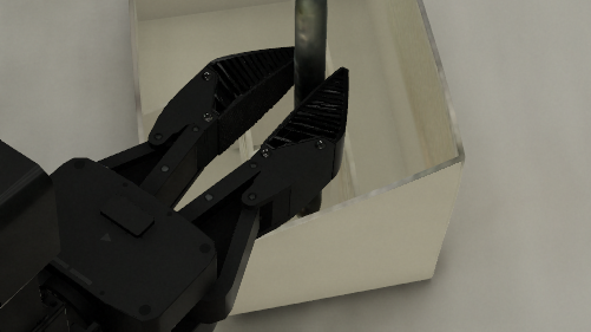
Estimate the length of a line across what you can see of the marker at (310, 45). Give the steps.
Real span: about 1.4 cm
Opposite edges: (295, 45), (326, 46)
Span in the image = sqrt((326 - 295)^2 + (46 - 45)^2) = 31 px
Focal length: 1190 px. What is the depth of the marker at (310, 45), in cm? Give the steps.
Depth = focal length * real span / span in the image = 1190 * 1.4 / 31 = 53.7 cm
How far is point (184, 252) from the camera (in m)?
0.47
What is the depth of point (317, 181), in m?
0.53
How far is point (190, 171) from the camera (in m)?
0.53
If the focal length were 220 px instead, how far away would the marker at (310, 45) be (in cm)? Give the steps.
Depth = focal length * real span / span in the image = 220 * 1.4 / 31 = 9.9 cm
